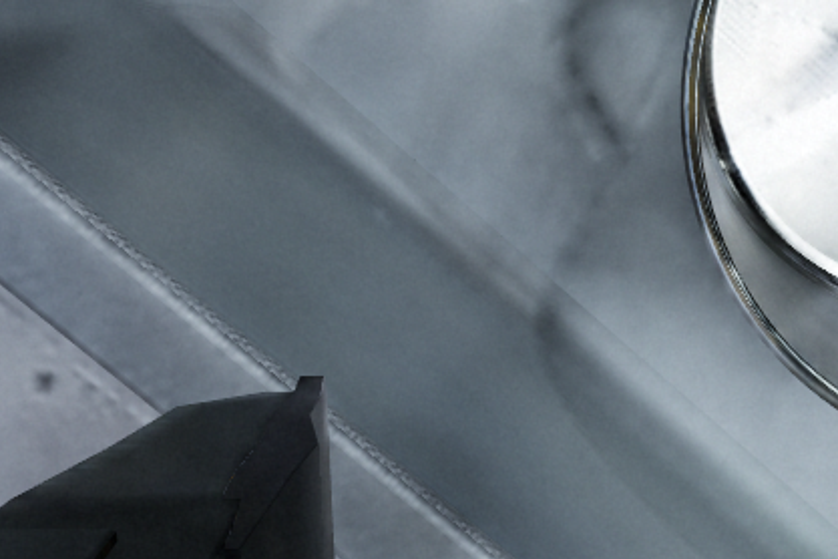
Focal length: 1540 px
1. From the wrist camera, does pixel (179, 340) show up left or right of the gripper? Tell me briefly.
Left!
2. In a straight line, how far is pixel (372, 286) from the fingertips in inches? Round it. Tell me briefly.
It's 4 in.
